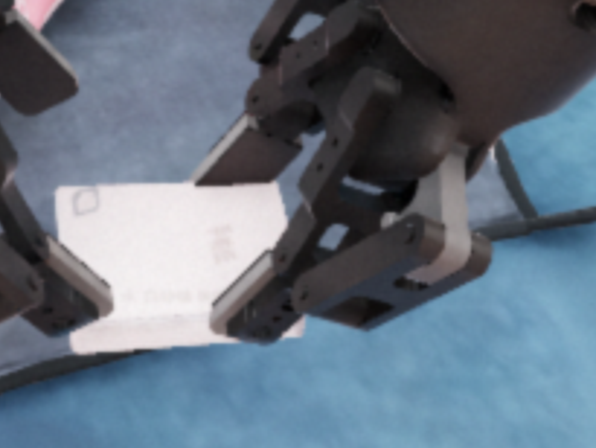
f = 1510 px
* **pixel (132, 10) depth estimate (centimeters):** 71.8
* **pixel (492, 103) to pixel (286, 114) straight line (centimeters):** 10.4
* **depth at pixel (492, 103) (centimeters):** 39.6
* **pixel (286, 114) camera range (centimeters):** 48.4
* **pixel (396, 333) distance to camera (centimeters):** 62.3
